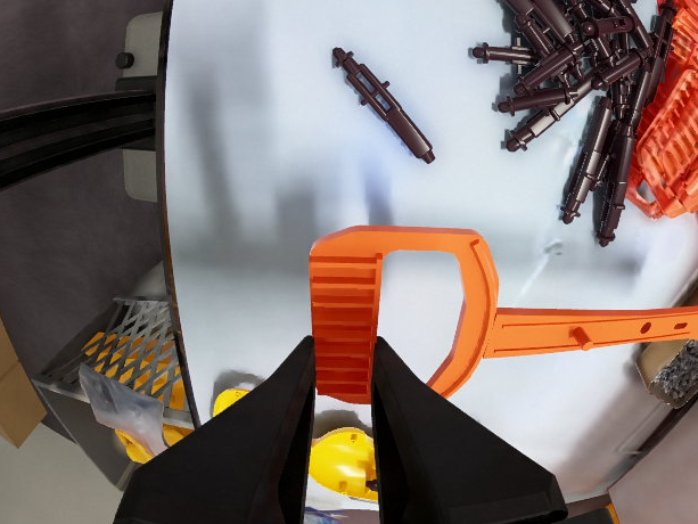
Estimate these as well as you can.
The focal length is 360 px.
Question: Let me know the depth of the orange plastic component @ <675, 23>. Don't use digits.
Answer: ninety-six millimetres

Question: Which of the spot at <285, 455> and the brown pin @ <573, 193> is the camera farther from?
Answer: the brown pin @ <573, 193>

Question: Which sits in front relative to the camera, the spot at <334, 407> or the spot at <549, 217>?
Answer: the spot at <549, 217>

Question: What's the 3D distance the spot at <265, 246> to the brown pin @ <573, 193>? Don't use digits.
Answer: one hundred fifty-nine millimetres

